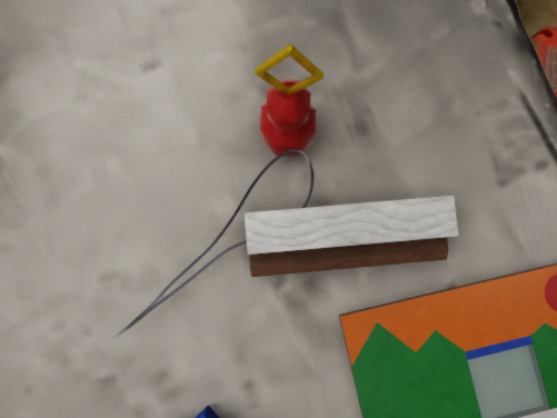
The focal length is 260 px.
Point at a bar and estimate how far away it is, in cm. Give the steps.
Location: (418, 218)
Edge pixels: (247, 245), (457, 227)
Size in the image = √((457 - 247)² + (245 - 227)²) = 211 px
Actual size ≈ 10.7 cm
Depth = focal length × actual size / size in the image = 260 × 10.7 / 211 = 13.2 cm
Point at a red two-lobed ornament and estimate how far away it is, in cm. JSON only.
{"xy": [287, 113], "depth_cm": 11.5}
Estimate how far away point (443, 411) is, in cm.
14.7
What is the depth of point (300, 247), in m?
0.13
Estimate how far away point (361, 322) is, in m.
0.15
